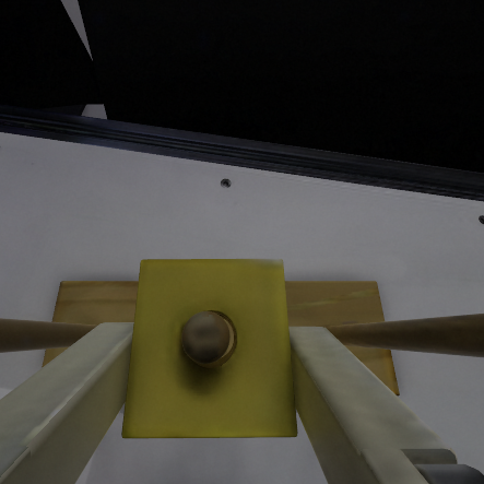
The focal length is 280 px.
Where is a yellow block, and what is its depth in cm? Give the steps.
Pixel: (238, 288)
Opposite edges: (131, 349), (290, 347)
Size in the image = √((290 − 131)² + (349 − 347)²) = 159 px
True size ≈ 4.9 cm
Distance from the camera = focal length × true size ÷ size in the image = 280 × 4.9 ÷ 159 = 8.6 cm
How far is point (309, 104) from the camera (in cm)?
41.0
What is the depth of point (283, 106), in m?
0.420
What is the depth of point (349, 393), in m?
0.059
